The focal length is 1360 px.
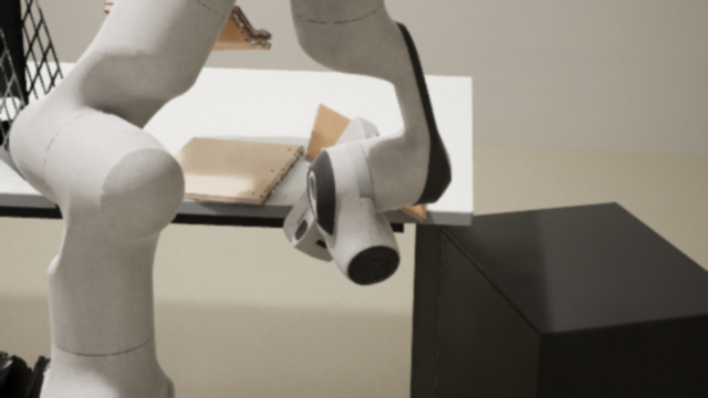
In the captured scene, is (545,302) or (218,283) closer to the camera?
(545,302)

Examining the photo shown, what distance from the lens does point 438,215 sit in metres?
2.033

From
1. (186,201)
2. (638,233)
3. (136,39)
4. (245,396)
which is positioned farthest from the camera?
(245,396)

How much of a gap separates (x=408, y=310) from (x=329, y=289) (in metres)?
0.238

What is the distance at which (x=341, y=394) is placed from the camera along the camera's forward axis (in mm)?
3016

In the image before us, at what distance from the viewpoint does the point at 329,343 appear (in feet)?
10.664

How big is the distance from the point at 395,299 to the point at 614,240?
914 millimetres

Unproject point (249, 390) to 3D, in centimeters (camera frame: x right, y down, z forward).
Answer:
(-23.3, 42.8, 302.4)

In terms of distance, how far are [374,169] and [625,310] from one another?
0.858m

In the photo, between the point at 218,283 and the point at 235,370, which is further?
the point at 218,283

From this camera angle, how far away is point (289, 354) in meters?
3.193

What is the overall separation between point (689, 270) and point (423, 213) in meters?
0.793

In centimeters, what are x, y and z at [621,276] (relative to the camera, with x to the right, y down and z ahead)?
(49.8, 14.5, 252.7)

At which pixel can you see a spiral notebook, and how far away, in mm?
(231, 167), 2164 mm

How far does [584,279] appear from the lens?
8.252 ft

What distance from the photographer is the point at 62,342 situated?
1.424 meters

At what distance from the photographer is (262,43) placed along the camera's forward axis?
213.9 cm

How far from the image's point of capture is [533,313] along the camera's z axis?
2.373 metres
